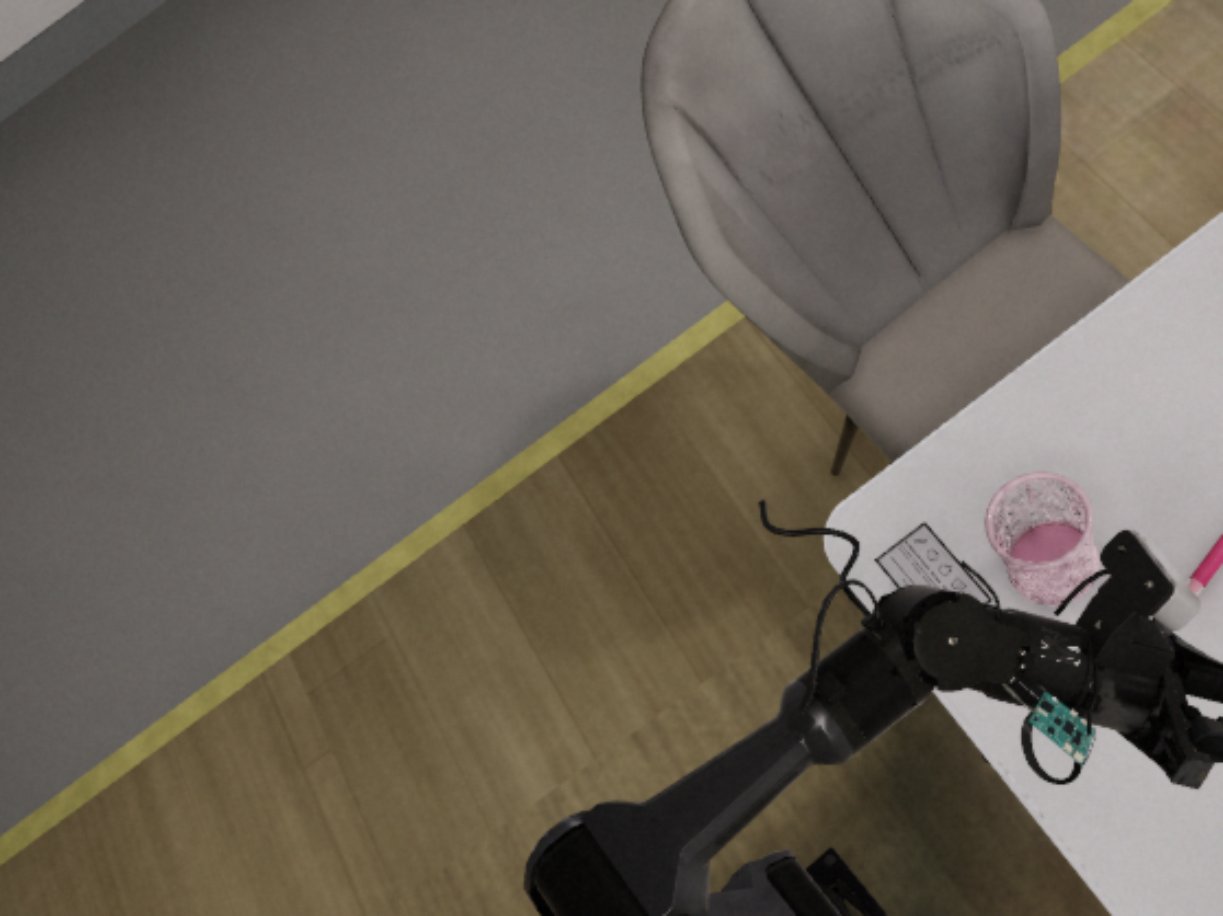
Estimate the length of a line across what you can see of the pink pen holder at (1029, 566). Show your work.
Physical size ≈ 8.2 cm
Opposite edges: (1003, 559), (1093, 509)
Apparent size = √((1093 − 1003)² + (559 − 509)²) = 103 px
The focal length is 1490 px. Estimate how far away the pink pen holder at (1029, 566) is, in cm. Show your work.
Distance from the camera = focal length × physical size ÷ apparent size = 1490 × 8.2 ÷ 103 = 118.6 cm
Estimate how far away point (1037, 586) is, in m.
1.294
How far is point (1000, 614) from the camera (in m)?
0.886
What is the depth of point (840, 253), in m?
1.735
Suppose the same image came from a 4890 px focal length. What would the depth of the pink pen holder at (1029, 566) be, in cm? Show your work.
Distance from the camera = focal length × physical size ÷ apparent size = 4890 × 8.2 ÷ 103 = 389.3 cm
